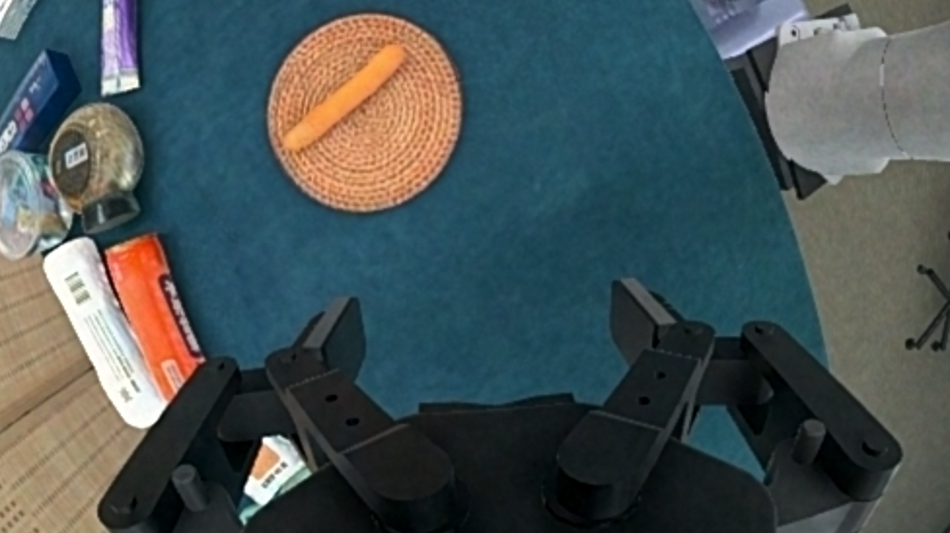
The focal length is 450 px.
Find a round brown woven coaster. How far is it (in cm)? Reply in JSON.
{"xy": [359, 152], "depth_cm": 34.9}
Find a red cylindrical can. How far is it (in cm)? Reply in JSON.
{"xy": [166, 337], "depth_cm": 30.5}
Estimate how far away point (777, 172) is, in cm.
41.2
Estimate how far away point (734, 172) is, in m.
0.394
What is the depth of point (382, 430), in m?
0.066
